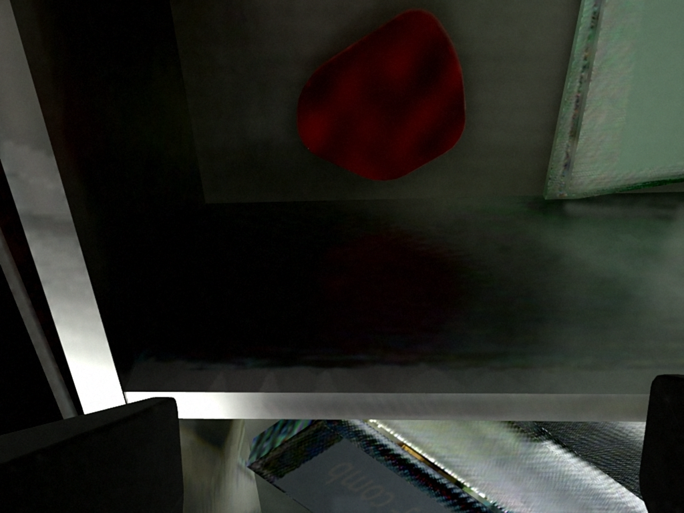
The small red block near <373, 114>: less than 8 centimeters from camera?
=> no
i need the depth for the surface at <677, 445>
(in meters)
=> It's about 0.070 meters away.
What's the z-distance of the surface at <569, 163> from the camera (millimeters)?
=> 184 millimeters from the camera.
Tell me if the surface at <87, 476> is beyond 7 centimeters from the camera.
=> no
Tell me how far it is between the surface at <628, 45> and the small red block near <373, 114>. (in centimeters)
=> Straight line: 6.2 centimeters.
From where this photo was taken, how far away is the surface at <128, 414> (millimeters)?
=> 61 millimeters.
